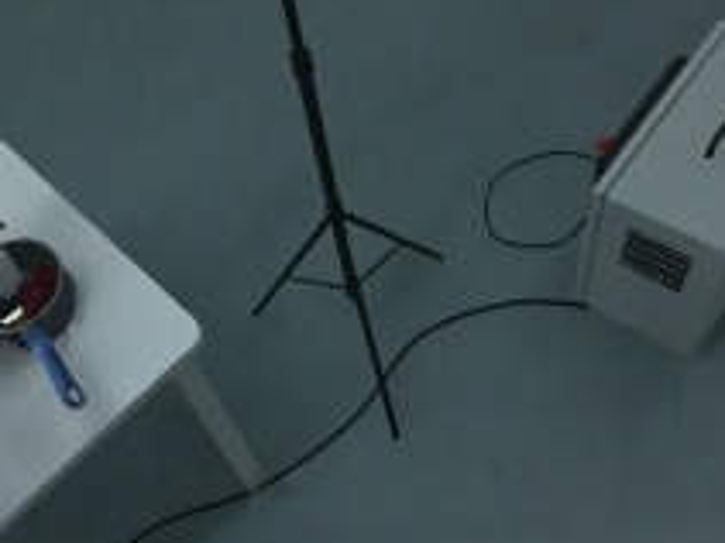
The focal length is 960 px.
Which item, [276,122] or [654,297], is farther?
[276,122]

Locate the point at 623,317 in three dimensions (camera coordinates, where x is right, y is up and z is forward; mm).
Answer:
(529, -98, 2132)

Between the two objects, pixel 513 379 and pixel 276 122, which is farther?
pixel 276 122

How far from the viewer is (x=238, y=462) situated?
6.238 feet

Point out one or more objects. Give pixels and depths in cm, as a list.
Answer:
- control box (661, 259): 187.0 cm

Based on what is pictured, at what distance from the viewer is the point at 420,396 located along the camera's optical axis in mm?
2142

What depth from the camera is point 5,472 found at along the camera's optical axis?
1.335 m

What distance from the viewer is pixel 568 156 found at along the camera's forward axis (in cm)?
241.2

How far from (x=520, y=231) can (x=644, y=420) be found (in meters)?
0.508

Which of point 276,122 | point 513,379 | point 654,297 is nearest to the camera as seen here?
point 654,297

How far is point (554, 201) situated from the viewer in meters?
2.355

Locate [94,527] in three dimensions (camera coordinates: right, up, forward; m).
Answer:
(-0.592, -0.567, 2.053)

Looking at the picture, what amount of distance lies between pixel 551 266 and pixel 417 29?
0.797 metres

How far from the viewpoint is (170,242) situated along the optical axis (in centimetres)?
240.6

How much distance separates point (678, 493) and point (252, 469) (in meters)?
0.830

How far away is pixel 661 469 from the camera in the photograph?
2026mm

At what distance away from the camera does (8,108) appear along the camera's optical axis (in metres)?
2.693

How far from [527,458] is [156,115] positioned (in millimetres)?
1339
